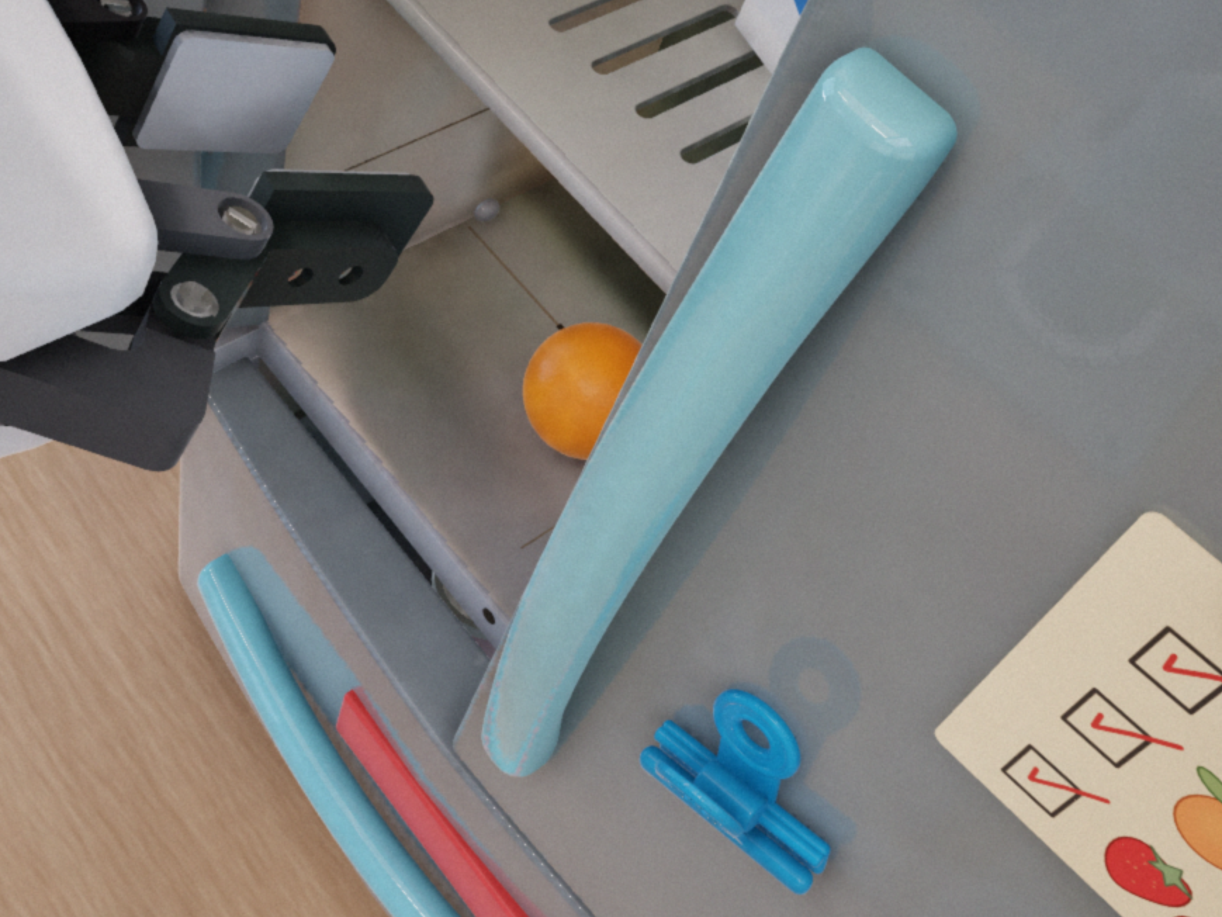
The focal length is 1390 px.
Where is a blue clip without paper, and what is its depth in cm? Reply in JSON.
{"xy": [723, 781], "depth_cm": 32.1}
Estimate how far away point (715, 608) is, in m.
0.302
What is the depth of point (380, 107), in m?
0.467
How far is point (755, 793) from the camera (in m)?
0.319
